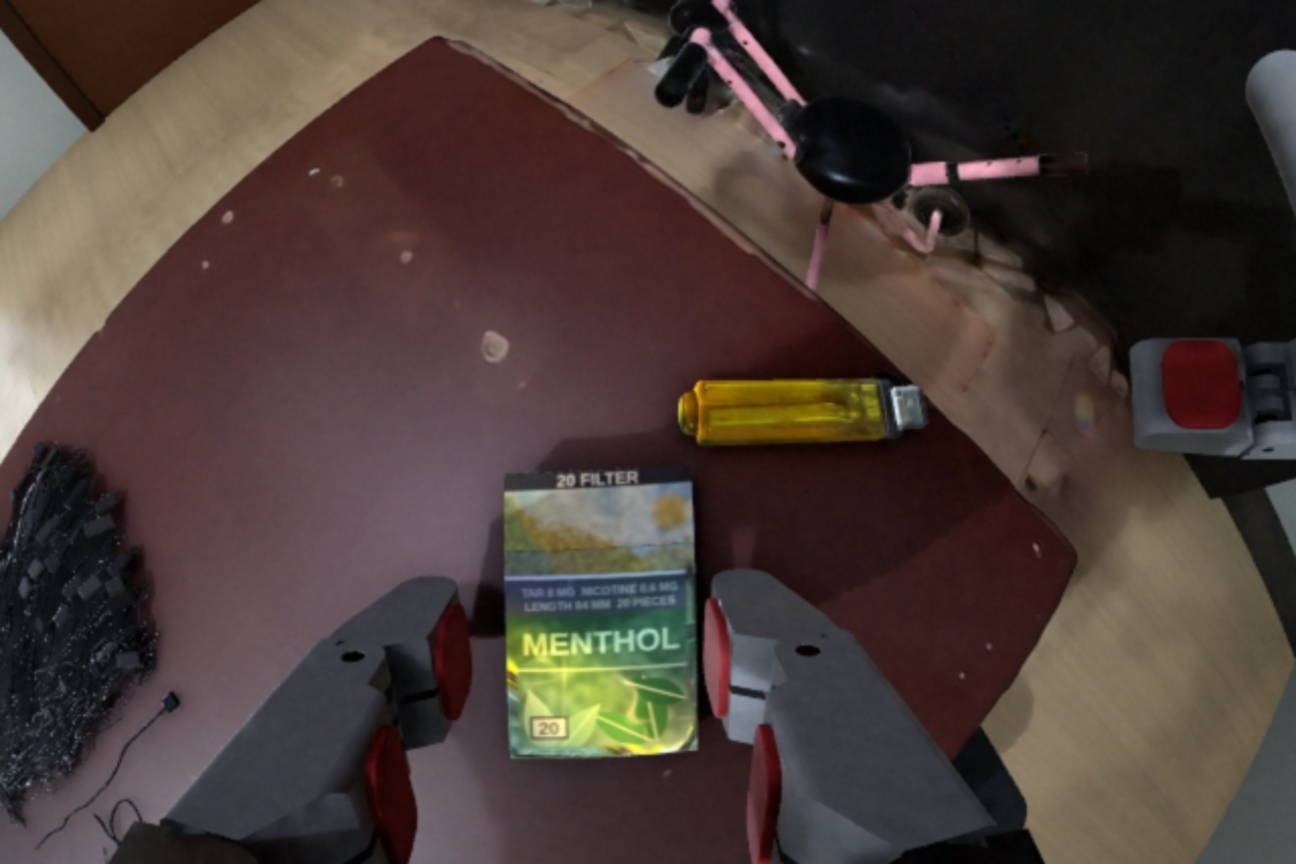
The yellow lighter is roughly 2.4 cm across.
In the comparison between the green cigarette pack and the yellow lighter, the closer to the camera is the green cigarette pack.
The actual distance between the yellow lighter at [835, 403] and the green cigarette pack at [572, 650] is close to 12.9 cm.
